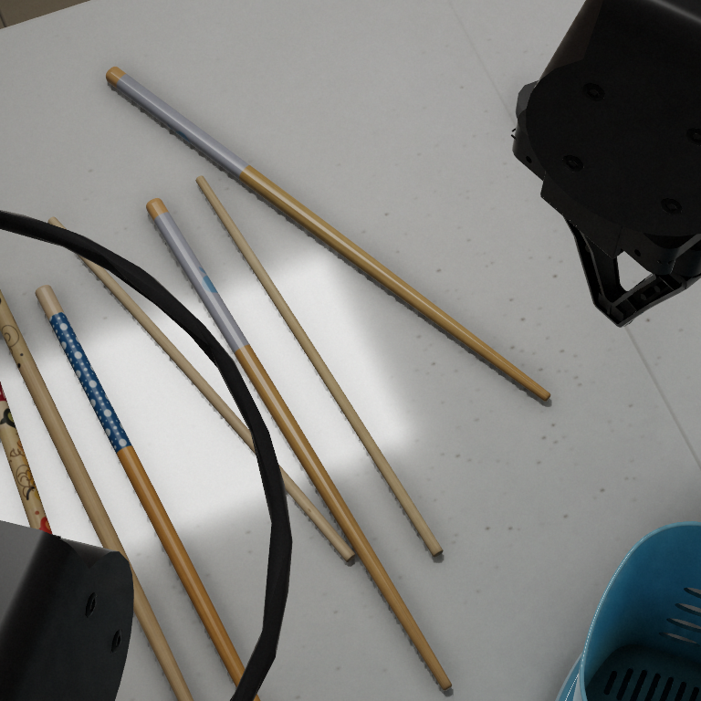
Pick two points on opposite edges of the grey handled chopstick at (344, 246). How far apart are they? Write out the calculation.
True size ≈ 24.3 cm
Endpoints: (107, 70), (548, 398)
Size in pixels = √((548 - 107)² + (398 - 70)²) = 550 px
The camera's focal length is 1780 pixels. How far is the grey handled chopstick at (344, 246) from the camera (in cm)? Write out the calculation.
Depth = focal length × true size / size in pixels = 1780 × 24.3 / 550 = 78.6 cm
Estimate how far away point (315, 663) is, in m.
0.687
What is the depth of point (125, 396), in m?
0.728
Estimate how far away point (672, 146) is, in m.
0.416
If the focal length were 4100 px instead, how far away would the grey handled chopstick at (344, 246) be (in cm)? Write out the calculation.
Depth = focal length × true size / size in pixels = 4100 × 24.3 / 550 = 181.1 cm
